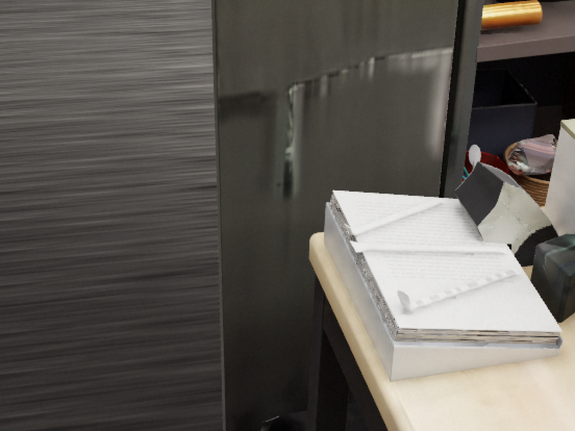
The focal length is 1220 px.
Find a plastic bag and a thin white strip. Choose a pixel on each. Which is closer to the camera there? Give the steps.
Plastic bag: at (540, 152), depth ≈ 209.6 cm
Thin white strip: at (416, 208), depth ≈ 159.7 cm
Comparison: 159.7 < 209.6
Answer: thin white strip
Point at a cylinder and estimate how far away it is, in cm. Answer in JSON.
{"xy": [514, 18], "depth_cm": 192.9}
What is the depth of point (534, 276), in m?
1.582
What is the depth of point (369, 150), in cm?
191.9
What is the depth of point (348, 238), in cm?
153.6
